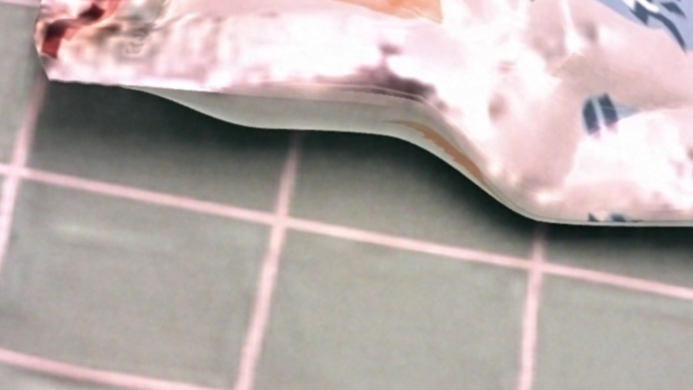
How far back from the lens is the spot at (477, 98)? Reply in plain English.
Somewhere near 0.523 meters.
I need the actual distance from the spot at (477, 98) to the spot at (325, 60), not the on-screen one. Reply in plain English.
roughly 0.028 meters
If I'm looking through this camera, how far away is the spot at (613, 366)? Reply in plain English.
Roughly 0.520 meters from the viewpoint.
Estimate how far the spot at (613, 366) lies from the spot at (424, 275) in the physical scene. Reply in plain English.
0.037 meters
